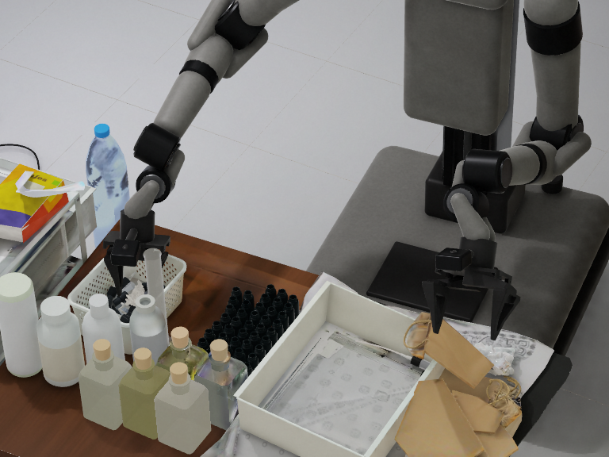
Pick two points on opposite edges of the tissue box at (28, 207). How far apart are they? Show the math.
Real size: about 10.0 cm
Endpoints: (4, 180), (43, 224)
Apparent size = sqrt((43 - 4)^2 + (224 - 180)^2) = 59 px
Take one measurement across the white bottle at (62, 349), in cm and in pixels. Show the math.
Real size: about 6.7 cm
Endpoints: (40, 353), (82, 347)
Apparent size = sqrt((82 - 40)^2 + (353 - 347)^2) = 42 px
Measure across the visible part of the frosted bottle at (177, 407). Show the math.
Real size: about 8.6 cm
Endpoints: (154, 410), (209, 405)
Apparent size = sqrt((209 - 154)^2 + (410 - 405)^2) = 55 px
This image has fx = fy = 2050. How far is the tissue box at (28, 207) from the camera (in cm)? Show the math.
Depth = focal length * real size / apparent size = 2050 * 10.0 / 59 = 347.5 cm
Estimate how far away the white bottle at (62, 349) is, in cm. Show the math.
Depth = focal length * real size / apparent size = 2050 * 6.7 / 42 = 327.0 cm
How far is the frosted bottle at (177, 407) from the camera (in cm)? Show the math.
Depth = focal length * real size / apparent size = 2050 * 8.6 / 55 = 320.5 cm
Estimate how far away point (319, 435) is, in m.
3.075
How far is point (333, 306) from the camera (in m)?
3.353
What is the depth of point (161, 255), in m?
3.360
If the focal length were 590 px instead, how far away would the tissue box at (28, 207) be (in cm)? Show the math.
Depth = focal length * real size / apparent size = 590 * 10.0 / 59 = 100.0 cm
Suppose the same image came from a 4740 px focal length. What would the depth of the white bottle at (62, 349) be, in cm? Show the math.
Depth = focal length * real size / apparent size = 4740 * 6.7 / 42 = 756.1 cm
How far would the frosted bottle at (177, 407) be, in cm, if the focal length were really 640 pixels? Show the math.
Depth = focal length * real size / apparent size = 640 * 8.6 / 55 = 100.1 cm
